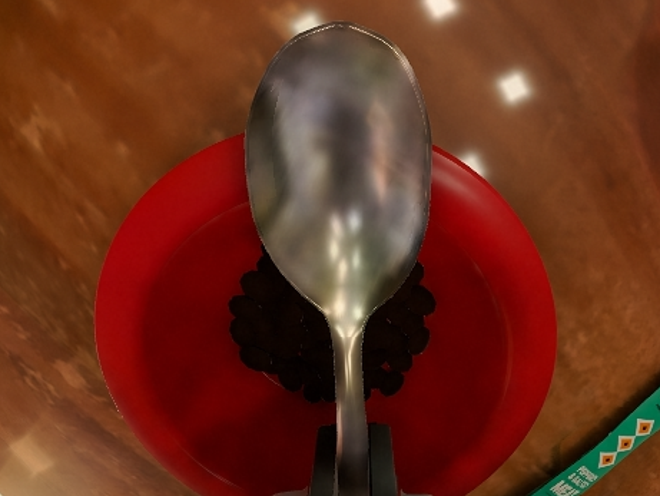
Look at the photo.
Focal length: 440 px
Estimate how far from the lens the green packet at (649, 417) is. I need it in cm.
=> Maybe 17.6 cm.
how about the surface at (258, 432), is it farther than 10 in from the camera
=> no
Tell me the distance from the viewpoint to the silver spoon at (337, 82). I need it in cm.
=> 8.6 cm from the camera.
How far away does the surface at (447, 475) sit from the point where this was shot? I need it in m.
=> 0.145 m from the camera.
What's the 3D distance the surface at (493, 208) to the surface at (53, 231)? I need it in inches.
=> Estimated: 6.8 in.
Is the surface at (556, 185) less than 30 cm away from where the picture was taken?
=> yes
